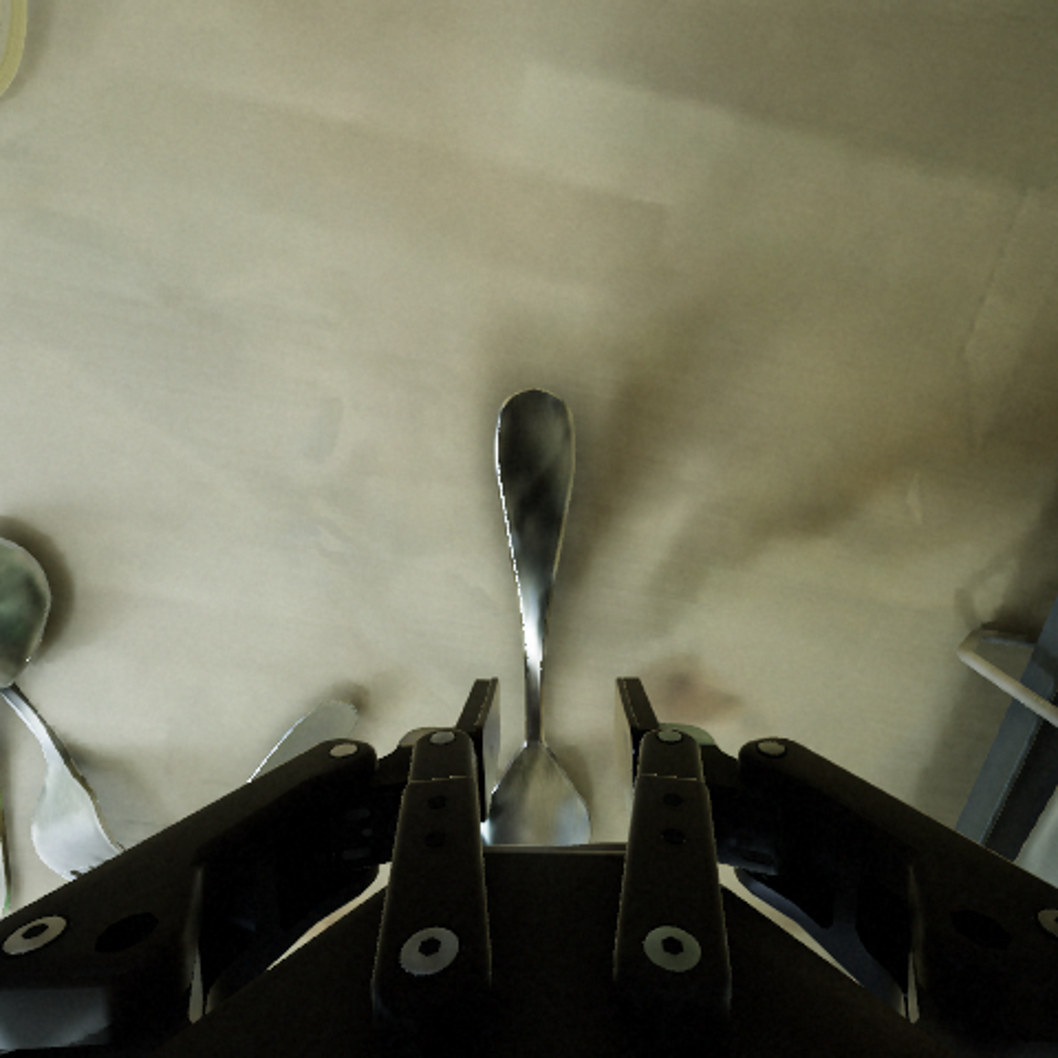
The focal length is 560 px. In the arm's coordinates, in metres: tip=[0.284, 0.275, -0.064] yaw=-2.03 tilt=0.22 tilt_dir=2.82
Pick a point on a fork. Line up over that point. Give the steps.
Fork: pixel (71, 818)
Where the gripper would land: (555, 658)
Error right in the image ≈ -0.162 m
Error up in the image ≈ -0.050 m
Image right, in the arm's axes = (cos(yaw), sin(yaw)) = (cos(-2.03), sin(-2.03)) = (-0.443, -0.896)
Image up, in the arm's axes = (-sin(yaw), cos(yaw)) = (0.896, -0.443)
Move = error right × image right + error up × image up = -0.162 × (-0.443, -0.896) + (-0.050) × (0.896, -0.443) = (0.027, 0.167) m
Target = tip + move = (0.284, 0.275) + (0.027, 0.167) = (0.311, 0.442) m
Distance to move = √(0.027² + 0.167²) = 0.169 m
Already lined up (within 0.02 m)? 0.169 ≥ 0.02, so no
